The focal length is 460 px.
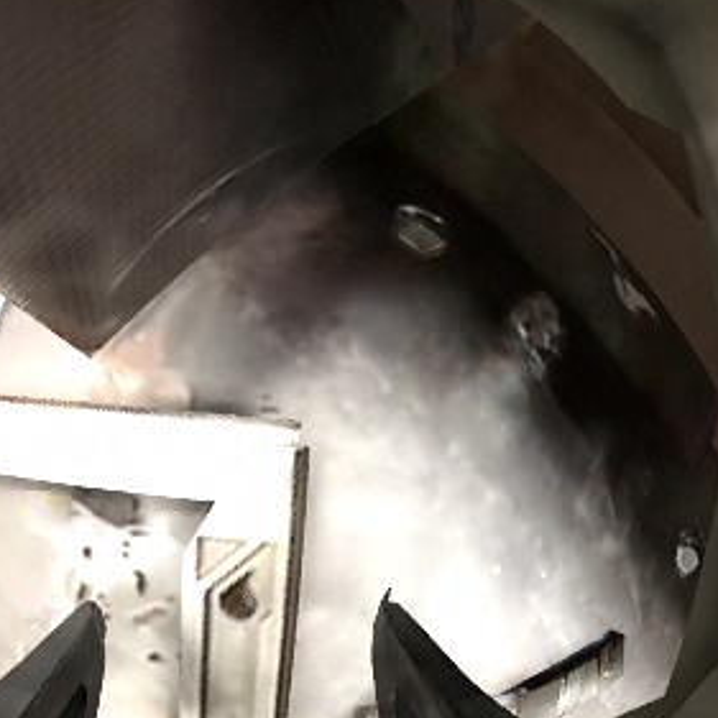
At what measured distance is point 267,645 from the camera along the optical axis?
121 mm

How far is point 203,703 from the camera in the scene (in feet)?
0.365

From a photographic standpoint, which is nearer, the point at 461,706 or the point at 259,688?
the point at 461,706

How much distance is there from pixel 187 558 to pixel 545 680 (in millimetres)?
150

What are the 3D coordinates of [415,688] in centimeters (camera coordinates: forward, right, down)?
(6.9, 1.3, 5.8)

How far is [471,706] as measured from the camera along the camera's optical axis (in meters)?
0.058

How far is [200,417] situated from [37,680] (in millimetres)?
85

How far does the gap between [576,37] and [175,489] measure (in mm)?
131

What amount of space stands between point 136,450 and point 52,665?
72 mm

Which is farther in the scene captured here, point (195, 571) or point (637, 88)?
point (195, 571)

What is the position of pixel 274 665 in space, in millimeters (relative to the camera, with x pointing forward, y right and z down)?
(120, -22, 95)

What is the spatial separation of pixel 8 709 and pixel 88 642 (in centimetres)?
3.0

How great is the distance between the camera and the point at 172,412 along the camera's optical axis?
0.124 metres

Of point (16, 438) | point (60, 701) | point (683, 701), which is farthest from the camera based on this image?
point (16, 438)

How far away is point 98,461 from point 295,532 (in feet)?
0.207

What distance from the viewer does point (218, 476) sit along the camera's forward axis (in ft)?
0.403

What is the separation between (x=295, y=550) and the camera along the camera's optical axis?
13.0 centimetres

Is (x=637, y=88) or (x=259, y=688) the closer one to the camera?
(x=637, y=88)

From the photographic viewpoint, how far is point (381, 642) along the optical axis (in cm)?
8.8

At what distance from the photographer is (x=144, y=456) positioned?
0.119 metres

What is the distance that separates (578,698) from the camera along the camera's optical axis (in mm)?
147

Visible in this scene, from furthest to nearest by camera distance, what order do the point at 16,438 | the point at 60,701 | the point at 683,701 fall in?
the point at 16,438
the point at 60,701
the point at 683,701

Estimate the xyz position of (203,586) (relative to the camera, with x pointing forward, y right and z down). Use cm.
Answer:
(12.1, -4.5, 6.8)
